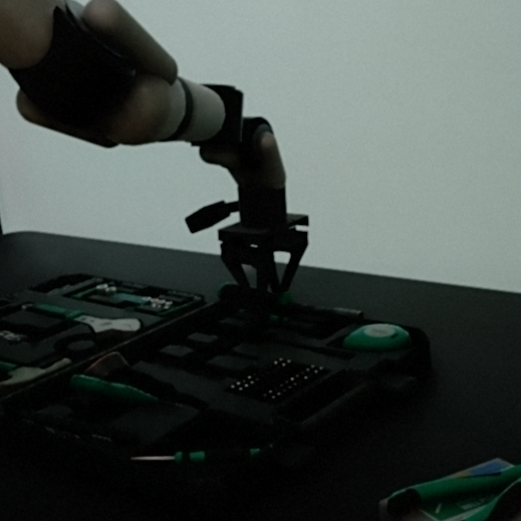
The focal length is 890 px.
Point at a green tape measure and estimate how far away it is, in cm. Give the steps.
Position in the image: (368, 340)
Edges: (344, 339), (410, 339)
Span in the image = 410 - 344 = 66 px
Actual span ≈ 6.3 cm
Distance = focal length × actual span / span in the image = 890 × 6.3 / 66 = 85.0 cm
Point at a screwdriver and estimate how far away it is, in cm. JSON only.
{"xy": [225, 455], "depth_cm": 70.6}
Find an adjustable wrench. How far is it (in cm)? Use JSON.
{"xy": [76, 319], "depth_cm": 104.2}
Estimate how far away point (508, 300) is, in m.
1.042
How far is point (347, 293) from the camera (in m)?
1.126
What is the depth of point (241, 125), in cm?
95.3
